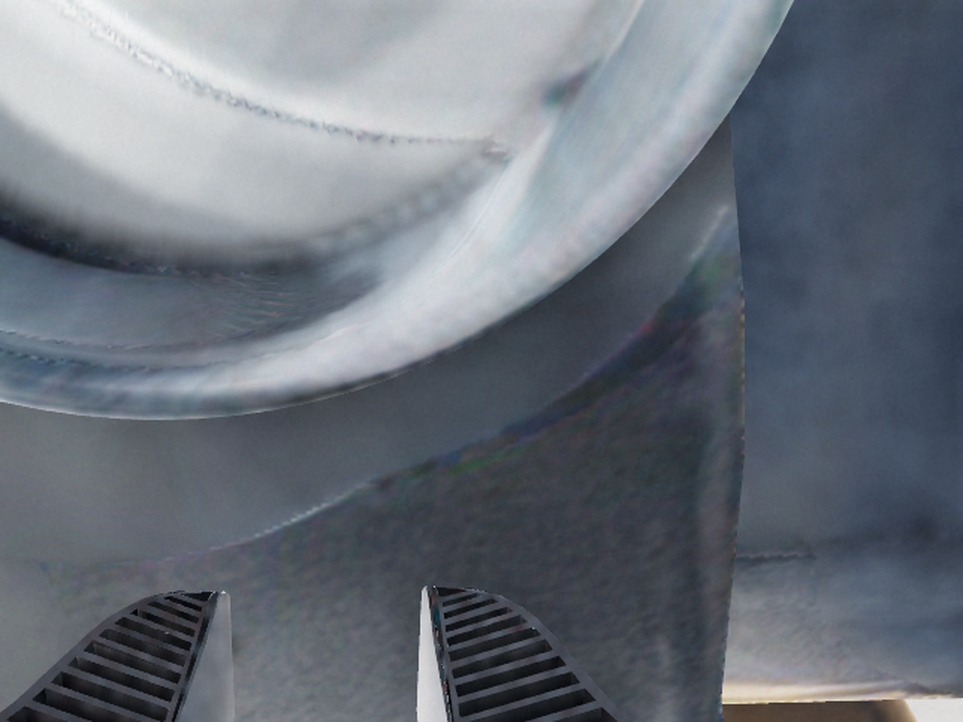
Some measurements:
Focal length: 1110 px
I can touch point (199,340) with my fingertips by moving 0.7 inches left, 1.8 inches up and 0.4 inches forward.
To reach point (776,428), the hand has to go right.
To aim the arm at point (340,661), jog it 0.0 inches right and 1.4 inches down.
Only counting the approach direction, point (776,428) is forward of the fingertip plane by 5.0 inches.
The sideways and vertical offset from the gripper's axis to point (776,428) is 4.4 inches right and 1.1 inches down.
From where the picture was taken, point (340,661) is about 8.5 inches away.
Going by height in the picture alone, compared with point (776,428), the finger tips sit lower.
